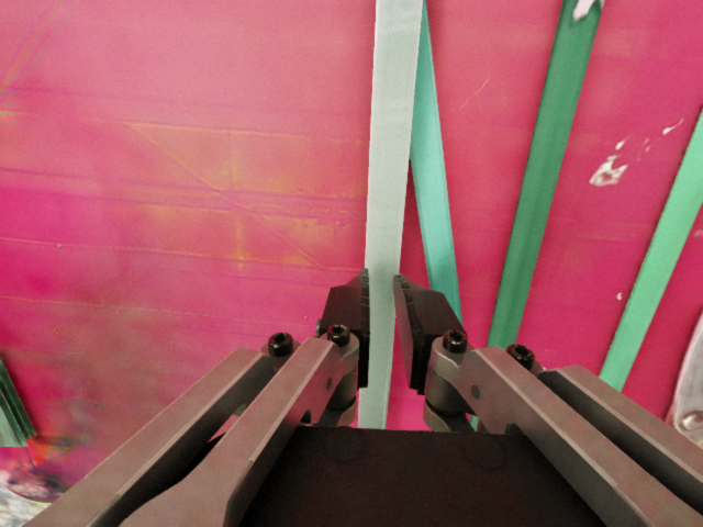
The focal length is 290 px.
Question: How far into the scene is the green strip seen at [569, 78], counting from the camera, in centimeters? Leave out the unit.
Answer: 12.8

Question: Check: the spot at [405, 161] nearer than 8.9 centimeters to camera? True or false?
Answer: False.

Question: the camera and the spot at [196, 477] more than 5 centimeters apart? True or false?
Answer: False.

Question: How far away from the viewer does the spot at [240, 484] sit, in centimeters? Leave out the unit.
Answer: 3.2

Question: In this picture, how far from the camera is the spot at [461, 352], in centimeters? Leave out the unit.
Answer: 6.5

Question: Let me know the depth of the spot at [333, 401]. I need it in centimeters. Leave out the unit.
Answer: 7.0

